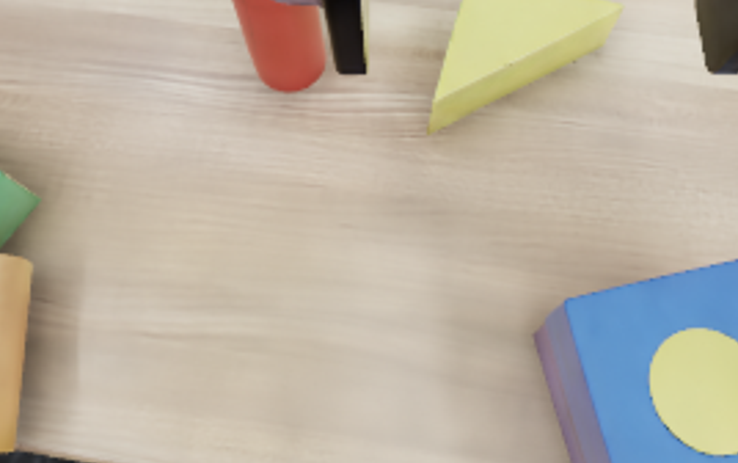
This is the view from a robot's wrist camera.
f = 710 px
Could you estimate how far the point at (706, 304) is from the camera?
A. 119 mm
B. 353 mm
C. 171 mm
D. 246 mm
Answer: D. 246 mm
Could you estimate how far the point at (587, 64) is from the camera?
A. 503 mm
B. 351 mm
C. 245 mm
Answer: B. 351 mm
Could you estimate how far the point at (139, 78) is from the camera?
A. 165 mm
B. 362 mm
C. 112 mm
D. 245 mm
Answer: B. 362 mm
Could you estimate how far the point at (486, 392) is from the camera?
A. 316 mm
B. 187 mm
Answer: A. 316 mm
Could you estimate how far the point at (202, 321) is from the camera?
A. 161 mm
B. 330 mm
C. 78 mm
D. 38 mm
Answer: B. 330 mm
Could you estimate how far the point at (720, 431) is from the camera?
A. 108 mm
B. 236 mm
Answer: B. 236 mm
